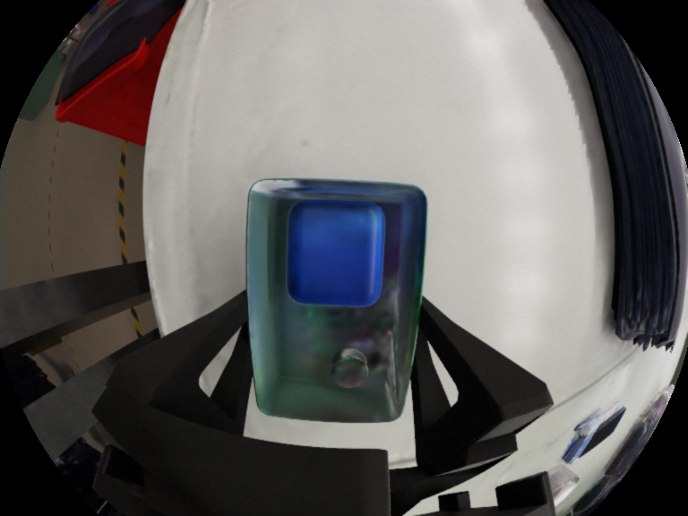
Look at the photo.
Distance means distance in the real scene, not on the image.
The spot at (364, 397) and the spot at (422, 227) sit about 9.2 centimeters from each other.
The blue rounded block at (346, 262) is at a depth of 9.6 centimeters.
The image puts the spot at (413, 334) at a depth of 9.4 centimeters.
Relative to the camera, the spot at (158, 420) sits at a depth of 3.3 centimeters.
